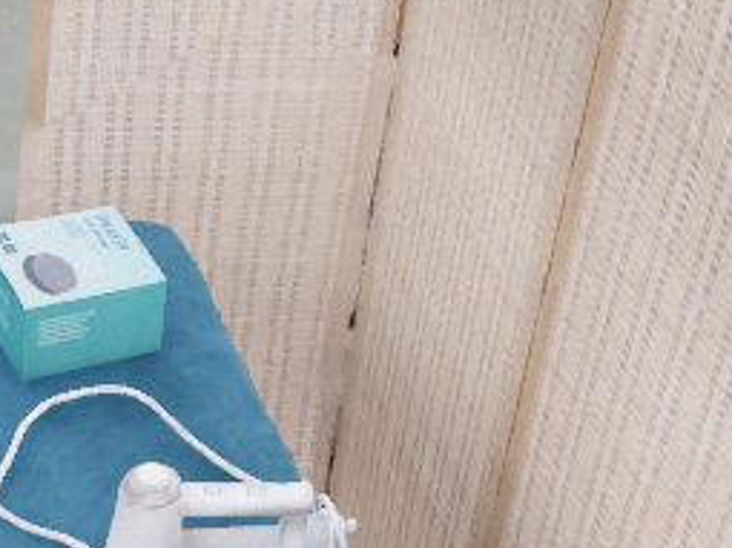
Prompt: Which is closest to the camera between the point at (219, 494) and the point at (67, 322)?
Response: the point at (219, 494)

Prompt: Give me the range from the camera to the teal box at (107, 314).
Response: 1.72 m

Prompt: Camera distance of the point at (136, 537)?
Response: 1.46 m

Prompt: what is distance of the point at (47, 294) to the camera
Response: 1.69 m

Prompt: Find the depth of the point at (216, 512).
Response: 1.47 m

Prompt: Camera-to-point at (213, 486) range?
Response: 1.48 m

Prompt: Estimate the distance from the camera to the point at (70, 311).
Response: 1.69 m

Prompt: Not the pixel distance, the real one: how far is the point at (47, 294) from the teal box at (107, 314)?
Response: 0.07 m

